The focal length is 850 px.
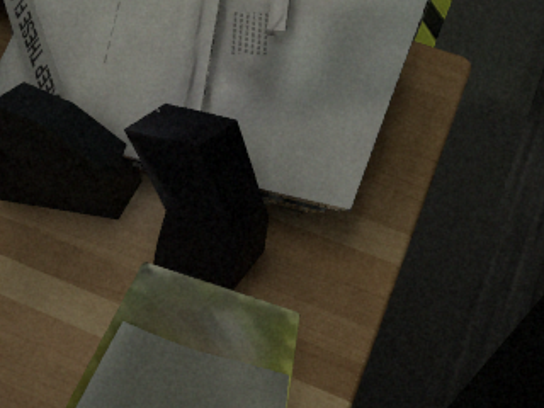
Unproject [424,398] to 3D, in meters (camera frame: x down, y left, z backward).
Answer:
(0.369, -0.287, -1.646)

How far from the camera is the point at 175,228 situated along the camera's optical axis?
0.517 m

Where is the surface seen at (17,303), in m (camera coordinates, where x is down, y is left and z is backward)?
(0.067, 0.172, -0.563)

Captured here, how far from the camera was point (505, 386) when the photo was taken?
1150 mm

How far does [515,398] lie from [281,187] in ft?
2.154

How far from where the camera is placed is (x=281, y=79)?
0.598 metres

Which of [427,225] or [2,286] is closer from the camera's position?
[2,286]

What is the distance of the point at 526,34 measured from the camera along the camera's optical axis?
2.128m

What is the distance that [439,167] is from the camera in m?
1.911

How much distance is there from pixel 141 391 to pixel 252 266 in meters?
0.205

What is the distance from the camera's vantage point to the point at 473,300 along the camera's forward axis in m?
1.758

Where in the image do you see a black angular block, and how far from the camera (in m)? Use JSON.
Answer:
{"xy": [55, 175], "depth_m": 0.562}

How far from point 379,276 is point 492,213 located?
1.331 m

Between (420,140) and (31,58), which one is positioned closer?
(31,58)

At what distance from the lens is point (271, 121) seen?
23.00 inches

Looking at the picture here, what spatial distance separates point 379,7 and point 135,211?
23.1cm

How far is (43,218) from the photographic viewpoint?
598mm

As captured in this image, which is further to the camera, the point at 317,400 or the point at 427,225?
the point at 427,225
